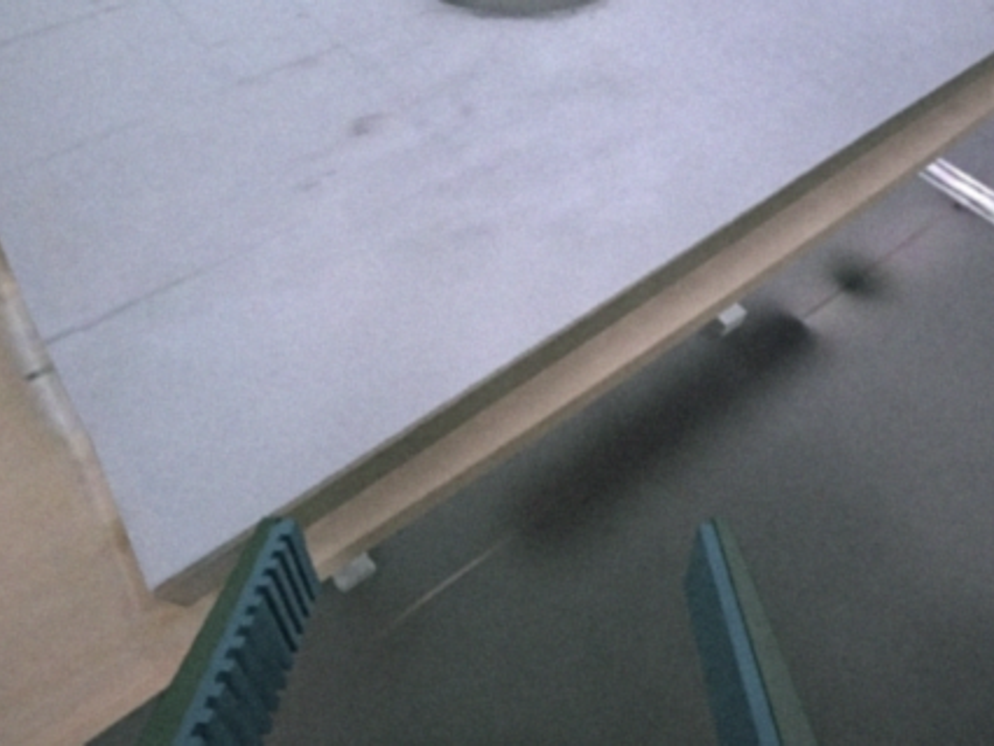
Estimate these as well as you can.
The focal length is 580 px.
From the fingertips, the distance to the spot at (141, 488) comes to 15.5 centimeters.
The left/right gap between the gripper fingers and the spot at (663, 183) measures 7.2 centimeters right.
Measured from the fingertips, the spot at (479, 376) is 11.0 centimeters away.
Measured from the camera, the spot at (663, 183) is 29.0 centimeters away.
